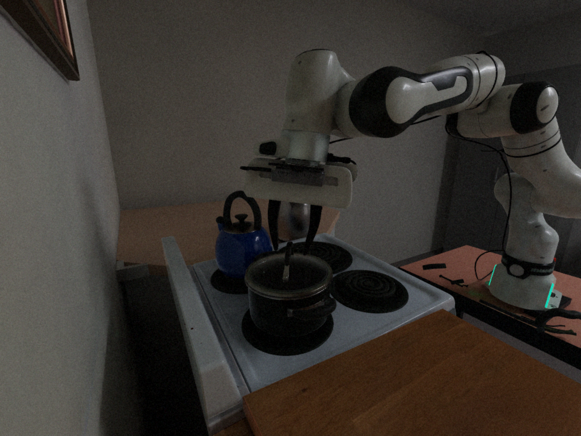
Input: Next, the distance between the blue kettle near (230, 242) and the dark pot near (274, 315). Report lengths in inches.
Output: 9.9
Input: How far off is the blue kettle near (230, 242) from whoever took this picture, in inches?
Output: 26.6
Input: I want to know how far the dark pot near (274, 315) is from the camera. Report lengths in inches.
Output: 19.2
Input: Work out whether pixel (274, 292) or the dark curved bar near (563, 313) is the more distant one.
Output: dark curved bar near (563, 313)
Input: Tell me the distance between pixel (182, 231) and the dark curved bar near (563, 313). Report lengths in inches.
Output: 50.5
